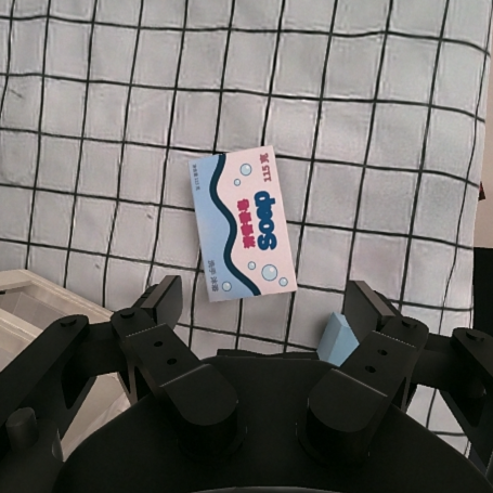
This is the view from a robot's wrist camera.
1. Teleop check — nudging the hand 0.9 inches forward, would it still be short of the surface at (x=218, y=280)?
yes
2. To grab the surface at (x=178, y=18), do I steer left or right? Answer in a sentence.
To line up with the surface at (x=178, y=18), the gripper must shift left.
3. How far should I advance the hand so its fingertips are level with the surface at (x=371, y=63) in inches? Answer in a sentence.
Measured along the approach axis, the fingertips are short of the surface at (x=371, y=63) by 3.7 inches.
4. Estimate the vertical offset, in the gripper frame, from the end-effector axis to the surface at (x=178, y=18). [inches] Answer in a sentence.
In the end effector frame, the vertical misalignment between the approach axis and the surface at (x=178, y=18) is 7.0 inches up.
5. What lateral and vertical jog brings the TCP onto the line toward the surface at (x=371, y=63) in inches? Answer in a sentence.
Depth aside, aligning with the surface at (x=371, y=63) needs a move of 3.1 inches right and 5.3 inches up.
